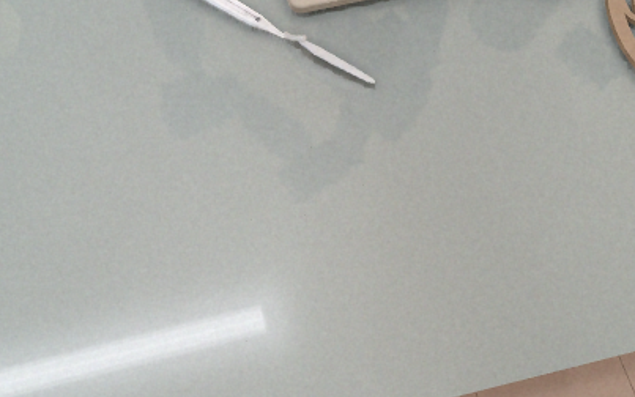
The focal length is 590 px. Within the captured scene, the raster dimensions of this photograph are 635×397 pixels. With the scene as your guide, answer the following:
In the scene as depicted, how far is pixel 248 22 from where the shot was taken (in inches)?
17.15

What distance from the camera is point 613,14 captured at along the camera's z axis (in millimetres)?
468

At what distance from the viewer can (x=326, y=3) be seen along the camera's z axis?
44.2 cm

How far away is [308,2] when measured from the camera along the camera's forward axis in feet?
1.437

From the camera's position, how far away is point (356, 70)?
1.408 ft

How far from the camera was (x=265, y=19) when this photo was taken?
0.438 metres

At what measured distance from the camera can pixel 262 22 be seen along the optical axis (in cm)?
43.7

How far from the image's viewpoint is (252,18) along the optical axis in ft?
1.440

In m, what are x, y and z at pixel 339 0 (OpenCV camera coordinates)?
(0.016, -0.149, 0.443)

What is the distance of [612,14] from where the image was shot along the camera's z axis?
0.467m

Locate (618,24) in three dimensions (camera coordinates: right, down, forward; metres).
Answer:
(0.231, -0.135, 0.465)
